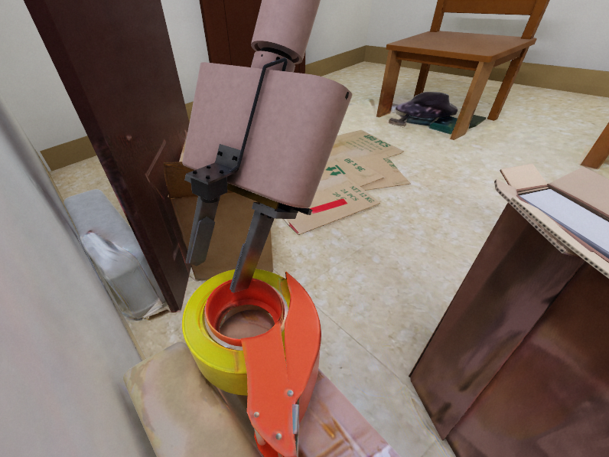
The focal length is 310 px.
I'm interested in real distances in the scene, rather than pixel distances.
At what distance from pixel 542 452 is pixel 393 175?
144.9 cm

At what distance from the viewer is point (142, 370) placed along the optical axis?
293mm

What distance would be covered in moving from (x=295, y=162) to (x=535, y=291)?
479 millimetres

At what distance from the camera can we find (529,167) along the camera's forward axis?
610mm

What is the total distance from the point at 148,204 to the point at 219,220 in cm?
25.3

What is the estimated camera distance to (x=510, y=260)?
0.583m

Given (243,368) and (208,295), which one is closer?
(243,368)

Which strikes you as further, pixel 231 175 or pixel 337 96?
pixel 231 175

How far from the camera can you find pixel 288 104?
24.9cm

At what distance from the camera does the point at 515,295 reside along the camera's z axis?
580mm

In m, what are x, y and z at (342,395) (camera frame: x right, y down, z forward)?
(0.030, 0.163, 0.299)

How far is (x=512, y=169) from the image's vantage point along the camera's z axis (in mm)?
603

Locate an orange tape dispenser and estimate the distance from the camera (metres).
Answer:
(268, 370), 0.249 metres

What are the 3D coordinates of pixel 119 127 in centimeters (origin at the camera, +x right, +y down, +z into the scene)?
(-48.3, -25.6, 73.4)

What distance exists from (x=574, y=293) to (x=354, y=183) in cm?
133.2

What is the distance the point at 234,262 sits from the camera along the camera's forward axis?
3.866ft

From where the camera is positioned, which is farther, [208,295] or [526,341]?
[526,341]

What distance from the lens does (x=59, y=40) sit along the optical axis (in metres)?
0.535
